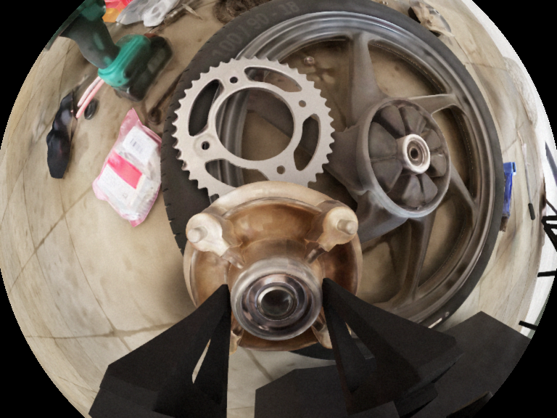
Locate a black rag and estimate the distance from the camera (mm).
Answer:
(68, 135), 212 mm

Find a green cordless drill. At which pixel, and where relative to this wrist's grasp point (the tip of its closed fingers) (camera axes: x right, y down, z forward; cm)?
(138, 67), offset (-20.8, -25.6, 8.3)

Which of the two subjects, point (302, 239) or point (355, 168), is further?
point (355, 168)

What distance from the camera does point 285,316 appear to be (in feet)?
0.30

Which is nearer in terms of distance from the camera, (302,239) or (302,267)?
(302,267)

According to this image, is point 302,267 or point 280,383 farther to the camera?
point 280,383

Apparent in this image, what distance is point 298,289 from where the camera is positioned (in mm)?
96

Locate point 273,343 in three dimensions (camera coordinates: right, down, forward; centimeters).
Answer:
(-0.3, 9.8, 12.0)

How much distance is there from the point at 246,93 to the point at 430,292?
1.270 ft

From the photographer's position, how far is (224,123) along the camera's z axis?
188mm

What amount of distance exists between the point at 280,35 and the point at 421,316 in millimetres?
437

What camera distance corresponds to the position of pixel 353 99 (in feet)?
0.68

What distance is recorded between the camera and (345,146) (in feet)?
0.66

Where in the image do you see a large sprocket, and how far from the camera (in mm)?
(192, 158), 166 mm

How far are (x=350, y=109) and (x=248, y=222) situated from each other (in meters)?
0.19

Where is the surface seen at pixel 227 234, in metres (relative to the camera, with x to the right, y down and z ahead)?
(-0.030, 0.015, 0.110)

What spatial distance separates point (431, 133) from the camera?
19.1 centimetres

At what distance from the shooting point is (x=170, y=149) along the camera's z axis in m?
0.17

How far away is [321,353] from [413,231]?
20.6 centimetres

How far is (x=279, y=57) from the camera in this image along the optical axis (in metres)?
0.20
